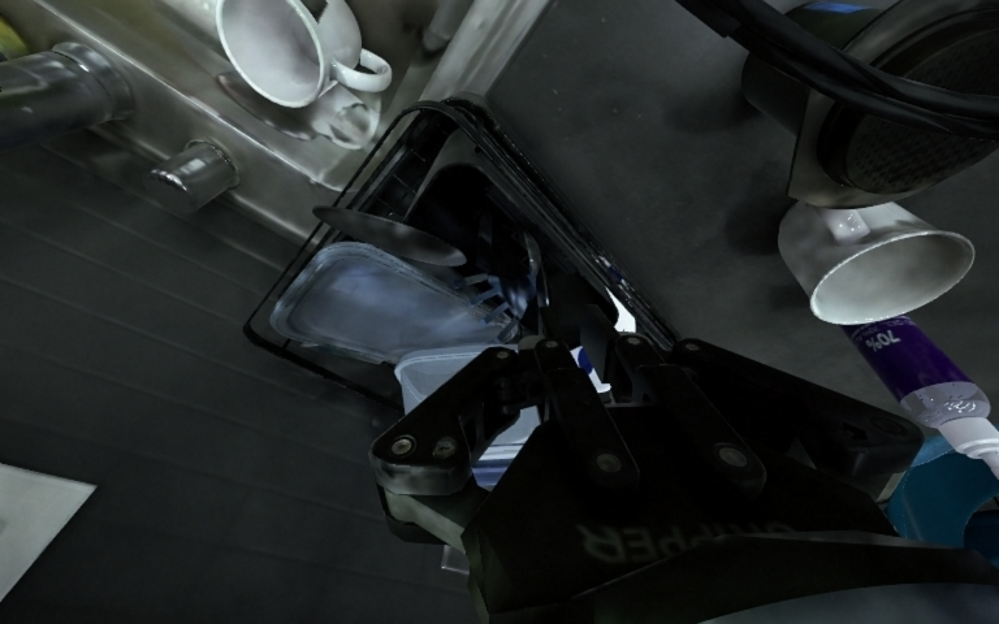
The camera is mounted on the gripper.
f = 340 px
The straight-line distance between the gripper tips and the black dish rack at column 467, row 105 is seventeen centimetres.
With respect to the gripper tips, the lateral displacement of the white cup at column 876, row 264 is thirty centimetres right.
To line the gripper up with the spot at pixel column 221, row 527, it should move twenty-eight centimetres left and twenty-two centimetres down.
Aiming the tool tip at the purple bottle at column 924, row 369 without moving forward requires thirty-three centimetres right and nine centimetres down.
